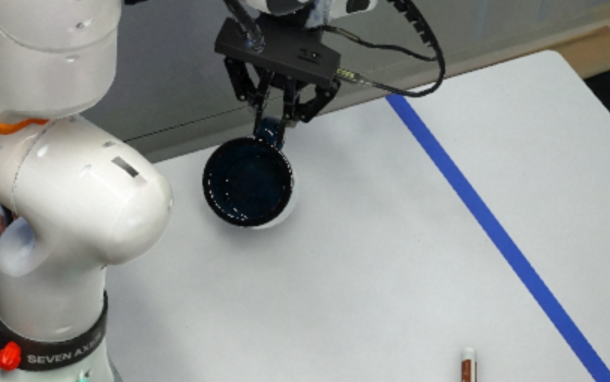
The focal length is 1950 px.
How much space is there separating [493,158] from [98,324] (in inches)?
27.16

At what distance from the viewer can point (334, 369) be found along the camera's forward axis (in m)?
2.189

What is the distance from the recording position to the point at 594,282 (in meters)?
2.320

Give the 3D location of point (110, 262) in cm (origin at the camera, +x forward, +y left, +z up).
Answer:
(178.4, 17.9, -6.6)

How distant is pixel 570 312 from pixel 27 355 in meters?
0.683

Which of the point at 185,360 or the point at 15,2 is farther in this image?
the point at 185,360

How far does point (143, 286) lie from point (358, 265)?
0.844 feet

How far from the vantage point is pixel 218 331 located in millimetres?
2211

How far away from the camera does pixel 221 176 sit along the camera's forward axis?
7.501 feet

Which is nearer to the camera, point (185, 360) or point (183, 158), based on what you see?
point (185, 360)

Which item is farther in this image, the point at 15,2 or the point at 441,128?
the point at 441,128

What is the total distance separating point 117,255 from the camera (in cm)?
177.2

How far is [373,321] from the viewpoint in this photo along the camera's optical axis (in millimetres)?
2244

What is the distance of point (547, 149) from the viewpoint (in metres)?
2.470

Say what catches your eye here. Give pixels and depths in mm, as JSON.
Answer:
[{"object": "dark blue mug", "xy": [249, 195], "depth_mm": 2305}]

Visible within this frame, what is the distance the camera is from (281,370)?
85.84 inches

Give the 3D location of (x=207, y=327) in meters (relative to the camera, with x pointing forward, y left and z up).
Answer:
(2.214, 0.111, -0.155)

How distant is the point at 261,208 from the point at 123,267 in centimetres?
17.8
